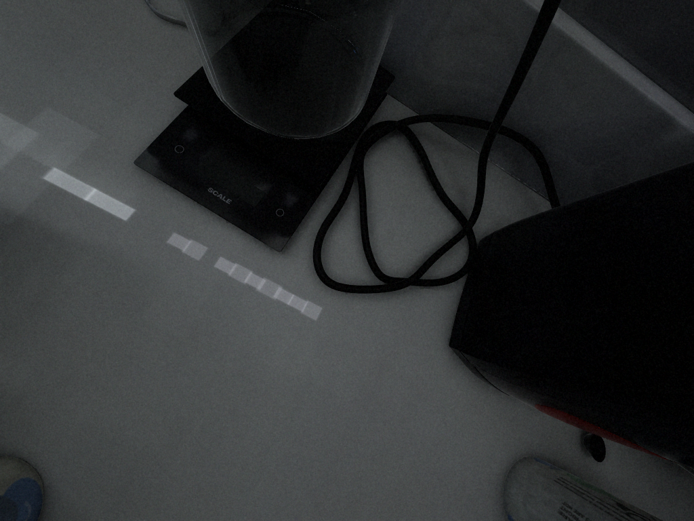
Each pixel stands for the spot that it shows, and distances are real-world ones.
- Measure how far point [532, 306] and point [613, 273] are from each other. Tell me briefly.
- As the crow flies, point [532, 306] to point [613, 273] is 4.0 cm.
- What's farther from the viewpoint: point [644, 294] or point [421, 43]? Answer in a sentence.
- Between point [644, 294] and point [421, 43], the more distant from the lens is point [421, 43].
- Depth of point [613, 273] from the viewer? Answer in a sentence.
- The estimated depth of point [613, 273] from the camera is 11.2 cm.
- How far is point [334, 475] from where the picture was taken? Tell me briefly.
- The range from the camera to point [334, 475] is 16.3 cm.
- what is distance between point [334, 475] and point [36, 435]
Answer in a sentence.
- Measured in 3D, the distance from point [334, 475] to point [36, 435] is 18.4 cm.
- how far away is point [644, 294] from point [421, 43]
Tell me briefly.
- The distance separating point [421, 43] and point [644, 294] is roughly 22.2 cm.
